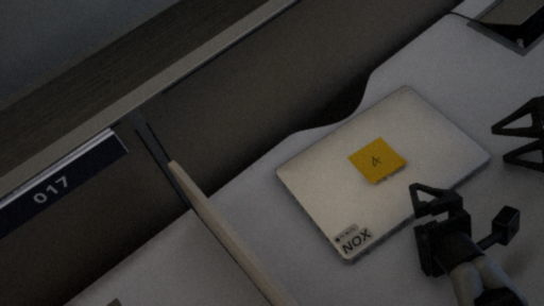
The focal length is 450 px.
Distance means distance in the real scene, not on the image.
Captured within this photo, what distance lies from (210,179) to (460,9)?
674 mm

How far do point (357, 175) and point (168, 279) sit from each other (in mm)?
374

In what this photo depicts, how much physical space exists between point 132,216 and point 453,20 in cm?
78.8

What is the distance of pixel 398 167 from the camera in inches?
31.35

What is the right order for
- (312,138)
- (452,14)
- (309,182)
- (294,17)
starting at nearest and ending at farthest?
(294,17), (309,182), (312,138), (452,14)

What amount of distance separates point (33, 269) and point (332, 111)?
651mm

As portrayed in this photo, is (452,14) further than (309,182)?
Yes

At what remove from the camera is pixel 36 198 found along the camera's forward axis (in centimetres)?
59.7

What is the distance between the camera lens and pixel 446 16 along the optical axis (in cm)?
100.8

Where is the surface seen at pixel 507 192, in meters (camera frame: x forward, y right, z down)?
(0.769, 0.401, 0.068)

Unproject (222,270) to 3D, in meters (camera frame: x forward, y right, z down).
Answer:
(0.758, -0.083, 0.197)

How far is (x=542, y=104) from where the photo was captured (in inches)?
26.92

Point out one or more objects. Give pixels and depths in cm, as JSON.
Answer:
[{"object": "desk divider panel", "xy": [265, 275], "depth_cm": 54.9}, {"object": "closed silver laptop", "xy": [309, 176], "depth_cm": 82.0}, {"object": "yellow sticky note", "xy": [380, 152], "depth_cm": 82.6}, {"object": "dark blue desk sign", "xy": [75, 175], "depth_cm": 61.7}]

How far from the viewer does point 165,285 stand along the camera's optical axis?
29.82 inches

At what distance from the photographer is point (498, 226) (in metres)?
0.637

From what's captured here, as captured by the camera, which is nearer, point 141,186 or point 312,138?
point 141,186

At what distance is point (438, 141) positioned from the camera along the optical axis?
2.697 feet

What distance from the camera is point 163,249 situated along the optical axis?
0.793m
